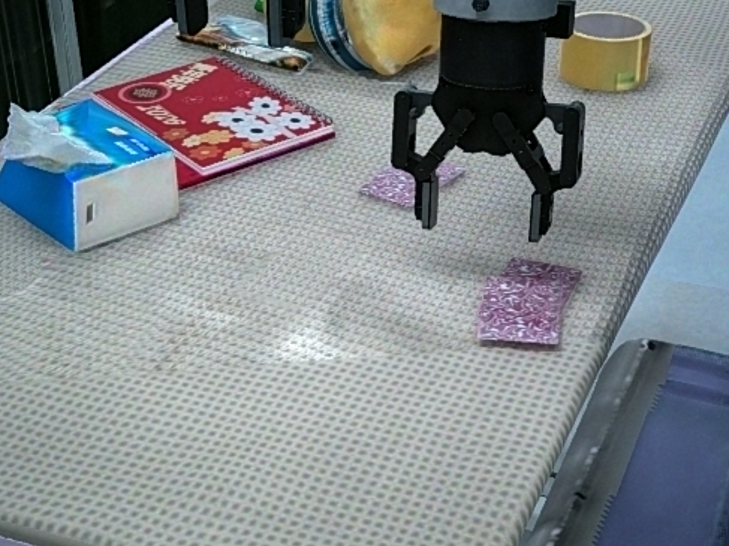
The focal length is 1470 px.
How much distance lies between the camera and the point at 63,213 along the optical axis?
1.15 meters

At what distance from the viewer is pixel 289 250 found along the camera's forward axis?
115.4 cm

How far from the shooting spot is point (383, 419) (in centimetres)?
96.1

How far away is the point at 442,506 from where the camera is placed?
34.83 inches

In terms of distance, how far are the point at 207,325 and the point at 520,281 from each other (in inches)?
9.24

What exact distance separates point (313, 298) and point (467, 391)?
16.2 cm

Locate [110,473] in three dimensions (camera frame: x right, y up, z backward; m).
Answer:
(-0.158, -0.125, -0.917)

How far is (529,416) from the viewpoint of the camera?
0.96 m

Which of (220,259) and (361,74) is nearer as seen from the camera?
(220,259)

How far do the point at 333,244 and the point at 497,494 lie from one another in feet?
1.08

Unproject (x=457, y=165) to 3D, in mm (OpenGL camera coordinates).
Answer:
(81, 94, -1279)

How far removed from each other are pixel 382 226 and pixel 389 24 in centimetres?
29.3

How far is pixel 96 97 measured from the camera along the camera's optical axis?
1388mm

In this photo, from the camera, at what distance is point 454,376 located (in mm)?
1002

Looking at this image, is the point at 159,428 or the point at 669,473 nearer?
the point at 159,428

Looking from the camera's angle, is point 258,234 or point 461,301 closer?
point 461,301

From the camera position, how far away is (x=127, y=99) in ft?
4.52
